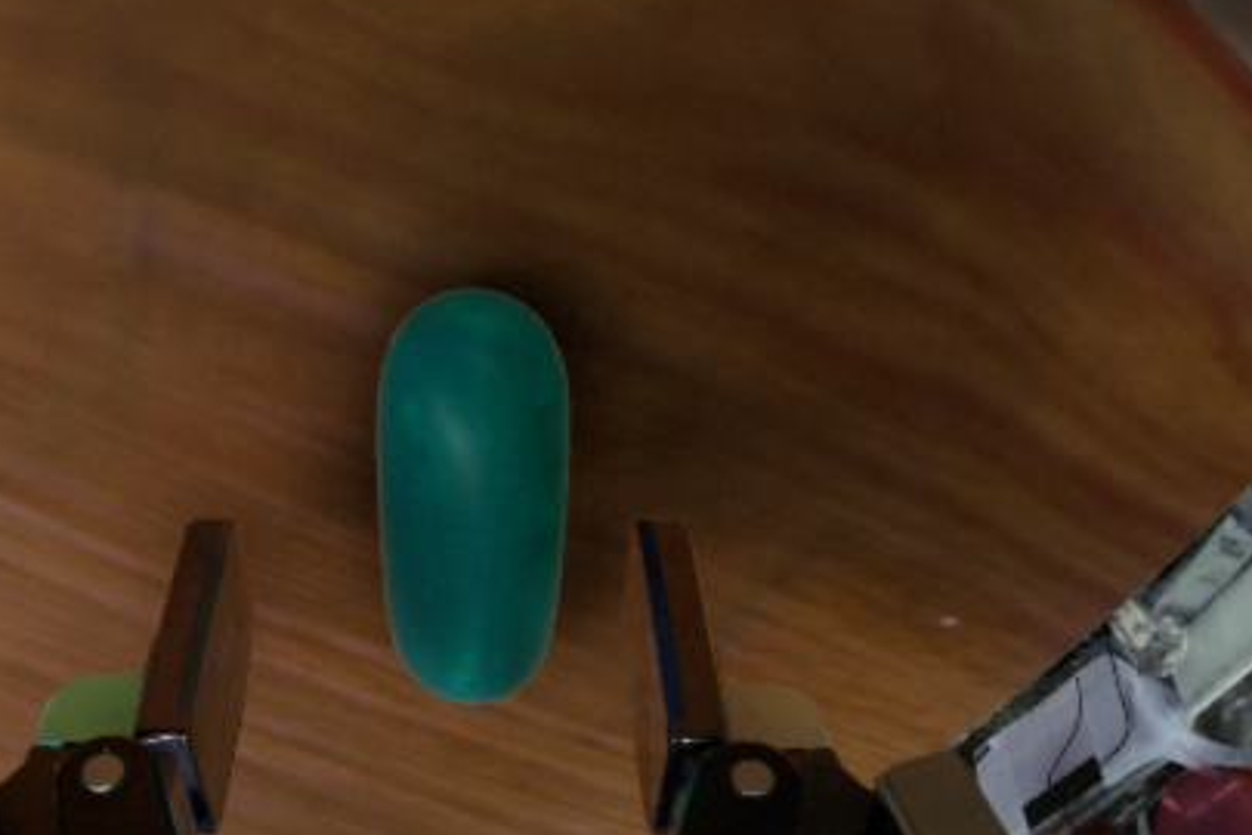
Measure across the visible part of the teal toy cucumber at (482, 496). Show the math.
Real size ≈ 2.4 cm
Endpoints: (377, 496), (565, 496)
Apparent size = 565 - 377 = 188 px
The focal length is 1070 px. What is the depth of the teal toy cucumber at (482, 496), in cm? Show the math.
Distance from the camera = focal length × real size / apparent size = 1070 × 2.4 / 188 = 13.7 cm
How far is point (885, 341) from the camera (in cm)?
14.1
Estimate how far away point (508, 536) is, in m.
0.135
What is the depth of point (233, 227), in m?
0.133
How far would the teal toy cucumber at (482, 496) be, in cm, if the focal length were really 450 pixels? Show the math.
Distance from the camera = focal length × real size / apparent size = 450 × 2.4 / 188 = 5.7 cm
